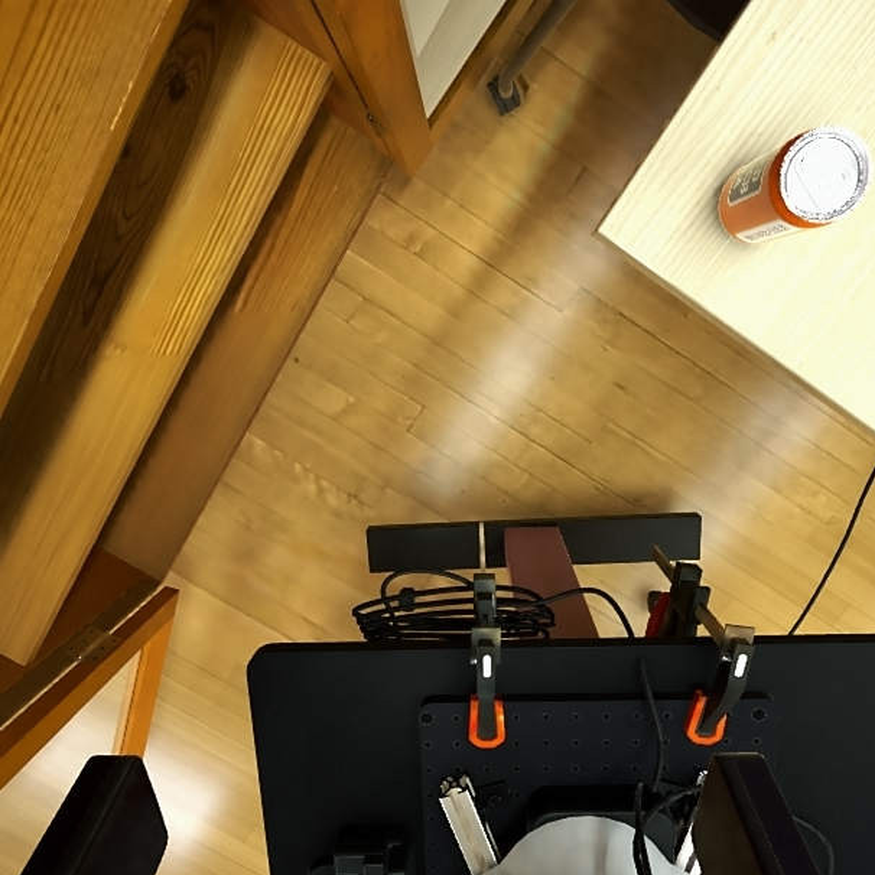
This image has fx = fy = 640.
1. lateral delta fingertips to the orange can near <794, 194>
Round it.
21 cm to the right
2. What would it take, sideways and vertically, for the arm to point at the spot at <843, 136>? Round it.
23 cm to the right, 9 cm up
3. camera image wise should i go up or down to be aiming at the orange can near <794, 194>
up
4. Lateral shift needed to align the end effector with the spot at <817, 176>? Round it.
22 cm to the right
5. Is the orange can near <794, 194> still farther away than 20 cm along the line the tool tip is pointing?
yep
